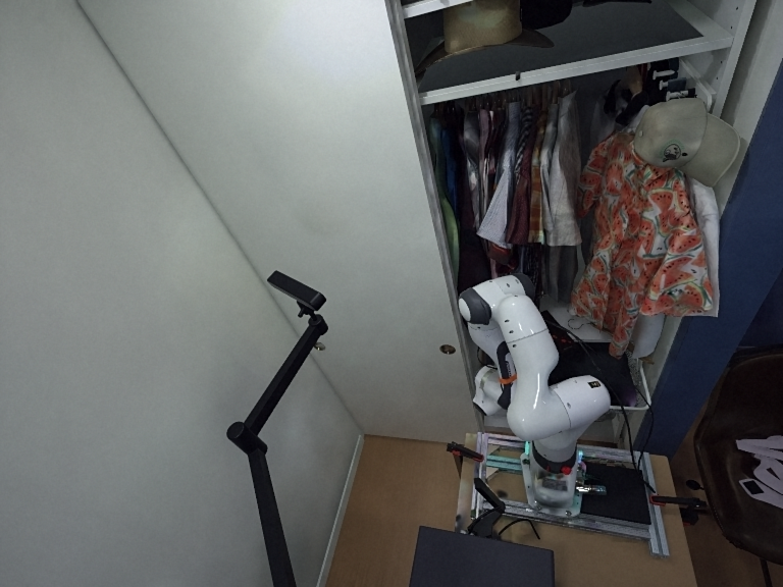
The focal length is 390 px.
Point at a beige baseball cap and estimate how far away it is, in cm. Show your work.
Position in the image: (690, 142)
Opposite edges: (643, 115), (734, 160)
Size in pixels = √((734 − 643)² + (160 − 115)²) = 102 px
Physical size ≈ 21.4 cm
Depth = focal length × physical size ÷ size in pixels = 390 × 21.4 ÷ 102 = 81.8 cm
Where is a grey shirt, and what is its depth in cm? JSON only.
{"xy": [553, 136], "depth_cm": 113.4}
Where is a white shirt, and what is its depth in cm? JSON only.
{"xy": [712, 225], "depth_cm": 91.9}
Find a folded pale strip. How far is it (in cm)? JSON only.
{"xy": [760, 493], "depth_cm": 134.9}
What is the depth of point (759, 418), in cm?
144.0
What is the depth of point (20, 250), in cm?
79.8
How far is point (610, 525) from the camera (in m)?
1.08
